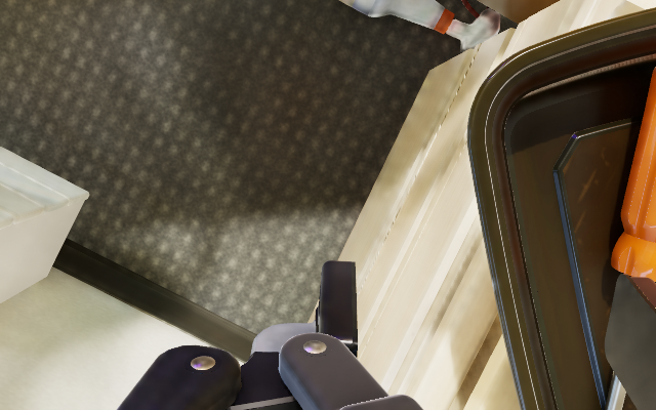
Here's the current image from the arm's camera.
Input: How much is the distance from pixel (627, 296) to pixel (293, 183)? Answer in inches. Reply in plain English.
Output: Measured in 3D, the distance from pixel (627, 296) to pixel (293, 183) is 35.5 inches.
Input: pixel (627, 296) further than 4.2 inches from cam
(Y/N)
Output: Y
Input: I'm trying to figure out how much farther back pixel (270, 106) is than pixel (21, 392). Any idea? Answer in inches. Reply in plain English.
Output: Measured from the camera, pixel (270, 106) sits behind pixel (21, 392) by 15.7 inches.
Input: How much distance separates the camera from pixel (93, 169)? Answer in inches. Reply in plain English.
Output: The distance between the lens and pixel (93, 169) is 40.9 inches.
Input: Depth to pixel (289, 249), please. Answer in inches. Reply in plain English.
Output: Pixel (289, 249) is at a depth of 41.6 inches.
Input: Is pixel (25, 139) more than 20 inches from where the picture was taken? (Y/N)
Output: Y
Input: Tell me the distance from the viewpoint to pixel (293, 183). Answer in inches. Reply in plain English.
Output: The distance from the camera to pixel (293, 183) is 41.2 inches.
